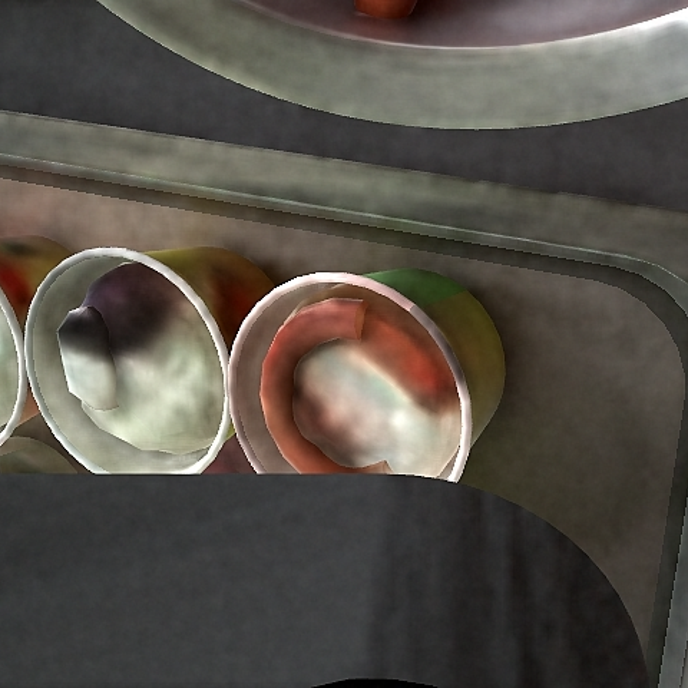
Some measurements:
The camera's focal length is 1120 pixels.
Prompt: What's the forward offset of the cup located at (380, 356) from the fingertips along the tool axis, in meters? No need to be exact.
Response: Approx. 0.24 m.

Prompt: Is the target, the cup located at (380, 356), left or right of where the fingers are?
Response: Left!

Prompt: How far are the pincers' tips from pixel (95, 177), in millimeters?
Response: I'd put it at 381 mm.

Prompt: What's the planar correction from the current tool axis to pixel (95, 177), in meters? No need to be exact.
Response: To line the gripper up with pixel (95, 177) in its own frame, it should move 0.15 m left and 0.03 m down.

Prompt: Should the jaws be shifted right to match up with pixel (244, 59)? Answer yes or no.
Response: no

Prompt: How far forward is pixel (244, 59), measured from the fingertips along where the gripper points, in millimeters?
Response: Roughly 197 mm.

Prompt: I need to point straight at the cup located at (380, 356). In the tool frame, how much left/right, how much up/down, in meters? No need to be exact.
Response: It's 0.03 m left and 0.07 m down in the gripper's frame.

